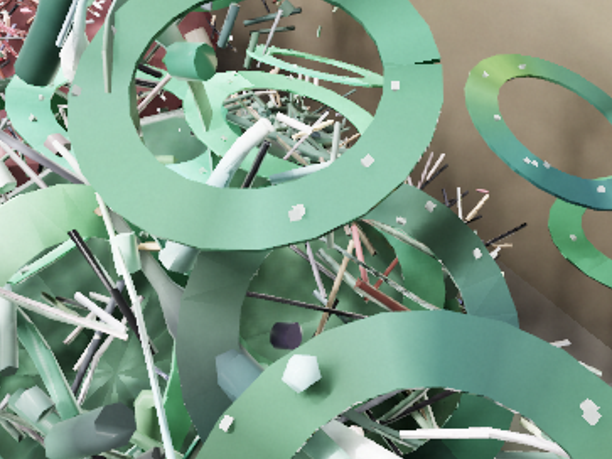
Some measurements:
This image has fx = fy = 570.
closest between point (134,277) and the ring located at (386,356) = the ring located at (386,356)
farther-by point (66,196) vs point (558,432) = 4.4 cm
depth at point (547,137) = 25.4 cm
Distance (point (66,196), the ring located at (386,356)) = 7.3 cm
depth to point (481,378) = 7.8 cm
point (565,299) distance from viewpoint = 34.0 cm
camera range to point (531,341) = 7.9 cm
